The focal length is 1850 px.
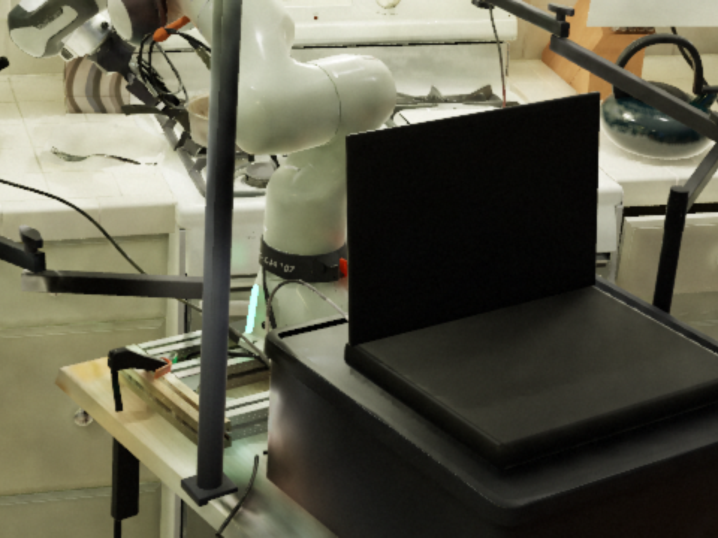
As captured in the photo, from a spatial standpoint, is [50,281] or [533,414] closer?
[533,414]

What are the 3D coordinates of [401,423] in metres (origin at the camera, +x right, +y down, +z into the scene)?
(0.047, 0.170, 2.033)

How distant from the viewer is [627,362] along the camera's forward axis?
7.003 ft

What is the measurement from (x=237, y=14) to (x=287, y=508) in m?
0.605

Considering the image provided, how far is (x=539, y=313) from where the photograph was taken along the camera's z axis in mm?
2243

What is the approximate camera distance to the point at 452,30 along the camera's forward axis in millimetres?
3470

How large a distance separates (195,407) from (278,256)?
0.775ft

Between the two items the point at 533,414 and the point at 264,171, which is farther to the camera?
the point at 264,171

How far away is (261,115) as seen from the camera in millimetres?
2325

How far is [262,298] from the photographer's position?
2.492 meters

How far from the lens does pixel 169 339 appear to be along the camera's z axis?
253.0cm

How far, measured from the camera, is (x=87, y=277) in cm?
214.4

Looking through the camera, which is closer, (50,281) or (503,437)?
(503,437)

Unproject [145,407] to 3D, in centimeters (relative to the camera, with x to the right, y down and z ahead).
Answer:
(-28.0, 18.2, 242.7)

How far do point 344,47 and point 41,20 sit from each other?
0.803 m

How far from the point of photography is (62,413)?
3.037 m

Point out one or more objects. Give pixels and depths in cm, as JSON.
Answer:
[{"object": "laptop", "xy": [440, 259], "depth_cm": 217.0}]

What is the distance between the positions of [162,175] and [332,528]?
3.324ft
